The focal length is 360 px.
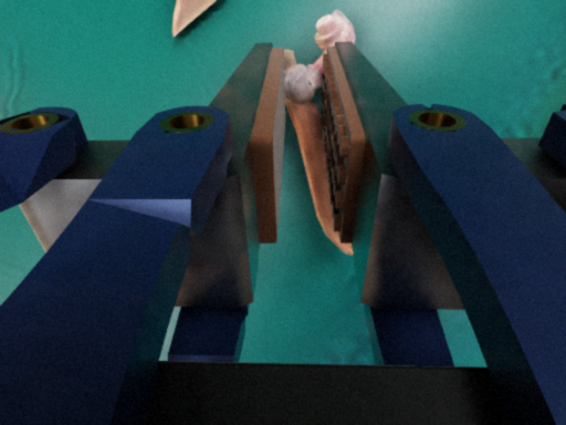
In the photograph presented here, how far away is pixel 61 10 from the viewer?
11.4 cm

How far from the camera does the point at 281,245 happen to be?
0.116m

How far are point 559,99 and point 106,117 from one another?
5.47 inches

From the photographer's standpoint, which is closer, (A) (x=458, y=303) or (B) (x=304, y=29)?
(A) (x=458, y=303)

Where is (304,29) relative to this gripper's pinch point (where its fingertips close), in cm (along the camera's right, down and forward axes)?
(0.1, -2.3, 1.4)

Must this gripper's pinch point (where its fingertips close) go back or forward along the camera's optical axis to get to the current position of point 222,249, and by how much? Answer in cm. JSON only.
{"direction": "back", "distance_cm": 5.0}

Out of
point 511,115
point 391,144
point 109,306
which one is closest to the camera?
point 109,306

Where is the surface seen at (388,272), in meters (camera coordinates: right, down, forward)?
(0.014, 0.008, 0.048)

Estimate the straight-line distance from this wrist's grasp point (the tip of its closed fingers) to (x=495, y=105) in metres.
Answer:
0.060

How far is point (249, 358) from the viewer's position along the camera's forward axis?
0.119 metres

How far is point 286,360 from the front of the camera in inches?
4.65

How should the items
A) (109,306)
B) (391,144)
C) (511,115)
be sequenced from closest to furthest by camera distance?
(109,306) → (391,144) → (511,115)

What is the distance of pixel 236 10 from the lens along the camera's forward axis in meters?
0.111

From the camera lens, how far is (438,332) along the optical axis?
0.164 feet

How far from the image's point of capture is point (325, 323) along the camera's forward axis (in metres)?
0.117

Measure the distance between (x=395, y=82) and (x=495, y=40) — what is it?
0.032 meters

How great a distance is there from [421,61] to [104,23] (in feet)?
0.323

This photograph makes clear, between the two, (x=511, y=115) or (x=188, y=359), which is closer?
(x=188, y=359)

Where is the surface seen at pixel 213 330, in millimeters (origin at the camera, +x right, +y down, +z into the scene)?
(-10, 16, 51)

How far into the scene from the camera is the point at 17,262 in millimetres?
120

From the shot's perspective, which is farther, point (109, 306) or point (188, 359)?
point (188, 359)

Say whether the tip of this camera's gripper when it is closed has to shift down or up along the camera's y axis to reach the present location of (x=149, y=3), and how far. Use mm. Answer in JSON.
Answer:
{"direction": "up", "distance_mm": 31}

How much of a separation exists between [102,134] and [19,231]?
4.3cm

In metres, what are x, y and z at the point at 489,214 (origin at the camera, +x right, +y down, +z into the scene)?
(0.015, 0.000, 0.027)

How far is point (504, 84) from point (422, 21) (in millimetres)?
31

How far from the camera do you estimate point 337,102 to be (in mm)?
65
